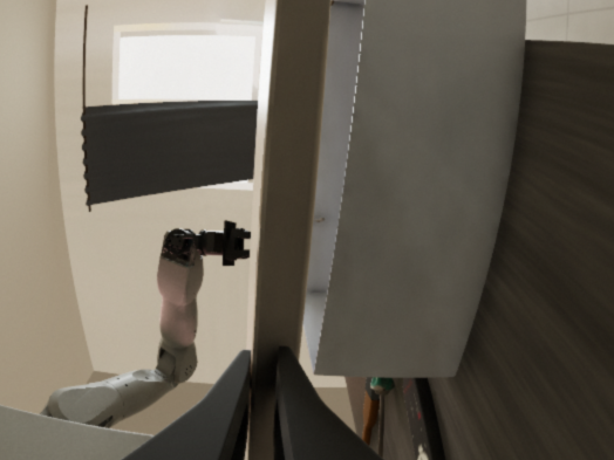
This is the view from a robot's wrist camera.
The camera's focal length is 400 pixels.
How far off is the spot at pixel x=302, y=211 from whoever took this picture? Report lengths in centimetres.
Answer:
I'd estimate 10.0 cm.
How far off is the green screwdriver seen at x=386, y=386 from whoever took this picture? Report lengths in centimetres.
Answer:
I'd estimate 42.5 cm.
How far off is the spot at pixel x=288, y=359 from whoever took this picture? Report lengths in centimetres.
Answer:
I'd estimate 9.5 cm.
